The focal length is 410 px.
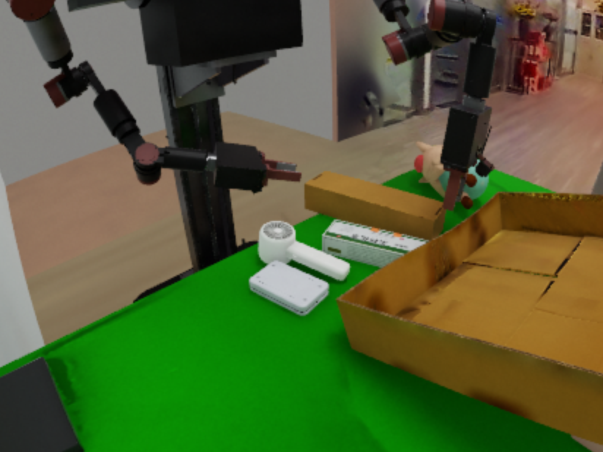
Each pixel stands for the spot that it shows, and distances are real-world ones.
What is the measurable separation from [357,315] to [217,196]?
31.21 inches

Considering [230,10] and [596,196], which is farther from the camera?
[230,10]

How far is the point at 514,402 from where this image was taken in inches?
12.27

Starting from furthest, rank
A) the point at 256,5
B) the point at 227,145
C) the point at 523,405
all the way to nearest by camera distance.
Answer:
the point at 227,145
the point at 256,5
the point at 523,405

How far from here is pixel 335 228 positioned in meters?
0.69

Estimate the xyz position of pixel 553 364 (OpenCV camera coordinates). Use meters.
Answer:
(0.201, 0.105, 0.266)

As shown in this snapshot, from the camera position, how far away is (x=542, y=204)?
0.65 meters

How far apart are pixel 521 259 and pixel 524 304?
0.458ft

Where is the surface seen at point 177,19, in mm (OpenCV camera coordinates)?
(-204, -357, 617)

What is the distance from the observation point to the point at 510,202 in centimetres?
70.4

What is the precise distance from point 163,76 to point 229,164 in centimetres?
35.4

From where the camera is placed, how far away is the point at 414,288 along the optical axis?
574 mm

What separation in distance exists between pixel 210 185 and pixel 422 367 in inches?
34.16

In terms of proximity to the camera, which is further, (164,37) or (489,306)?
(164,37)

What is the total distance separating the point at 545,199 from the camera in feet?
2.12

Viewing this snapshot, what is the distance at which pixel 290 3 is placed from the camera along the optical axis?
0.76 metres

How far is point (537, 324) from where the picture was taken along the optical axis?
423 millimetres
